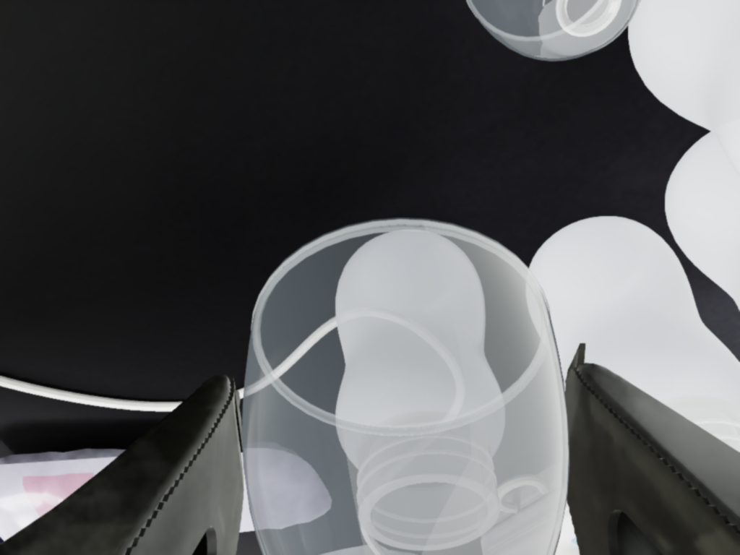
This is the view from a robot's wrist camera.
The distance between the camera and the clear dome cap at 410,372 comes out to 6.4 centimetres.
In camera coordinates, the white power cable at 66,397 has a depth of 27.6 centimetres.
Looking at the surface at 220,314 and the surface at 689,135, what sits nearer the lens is the surface at 689,135.
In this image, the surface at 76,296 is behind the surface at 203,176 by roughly 3.3 centimetres.
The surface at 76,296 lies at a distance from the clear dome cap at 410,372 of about 21.7 centimetres.
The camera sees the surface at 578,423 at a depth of 7.8 centimetres.
